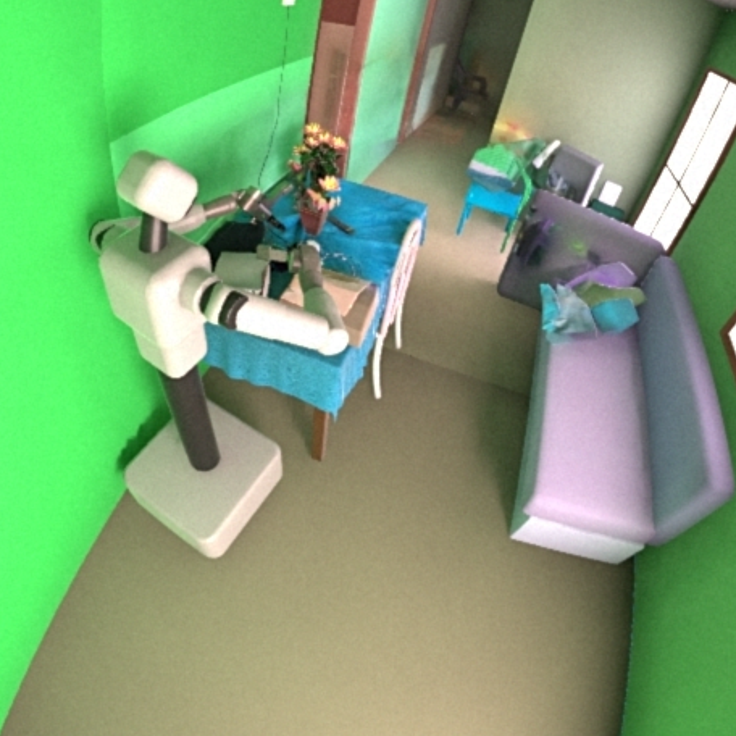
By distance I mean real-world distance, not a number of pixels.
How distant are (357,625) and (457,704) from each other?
1.674ft

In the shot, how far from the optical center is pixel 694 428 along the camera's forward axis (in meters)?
1.520

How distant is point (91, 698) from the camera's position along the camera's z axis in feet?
4.009

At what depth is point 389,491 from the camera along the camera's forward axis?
2.023 m

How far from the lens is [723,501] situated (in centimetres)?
130.1

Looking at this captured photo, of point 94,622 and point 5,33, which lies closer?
point 5,33

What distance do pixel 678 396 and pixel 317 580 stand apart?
175.3cm

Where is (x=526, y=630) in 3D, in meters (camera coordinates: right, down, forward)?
(0.640, 1.119, 1.642)

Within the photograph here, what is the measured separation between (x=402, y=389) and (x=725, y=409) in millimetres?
1603

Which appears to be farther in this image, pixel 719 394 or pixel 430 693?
pixel 719 394

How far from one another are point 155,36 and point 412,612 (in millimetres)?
2212

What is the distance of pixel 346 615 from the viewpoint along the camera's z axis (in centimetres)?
163.4

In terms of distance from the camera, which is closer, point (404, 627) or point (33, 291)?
point (33, 291)

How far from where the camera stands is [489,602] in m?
1.718

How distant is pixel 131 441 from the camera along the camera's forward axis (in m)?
1.781

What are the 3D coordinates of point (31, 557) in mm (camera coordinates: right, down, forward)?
(-1206, 676, 1238)

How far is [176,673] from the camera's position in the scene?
4.505 ft

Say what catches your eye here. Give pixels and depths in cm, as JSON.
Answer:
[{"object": "flower planter", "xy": [318, 202], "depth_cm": 171.3}]
